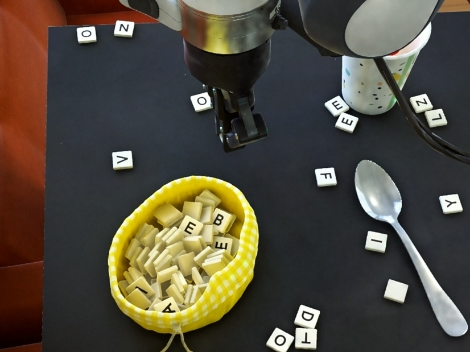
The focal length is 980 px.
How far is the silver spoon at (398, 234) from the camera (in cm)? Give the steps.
Real span ≈ 19.3 cm
Opposite edges: (361, 161), (451, 336)
Span in the image = √((451 − 361)² + (336 − 161)²) = 197 px
Distance from the camera = focal length × real span ÷ span in the image = 980 × 19.3 ÷ 197 = 96.0 cm
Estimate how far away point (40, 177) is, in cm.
130.0
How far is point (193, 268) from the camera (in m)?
0.89
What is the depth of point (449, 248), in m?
0.95
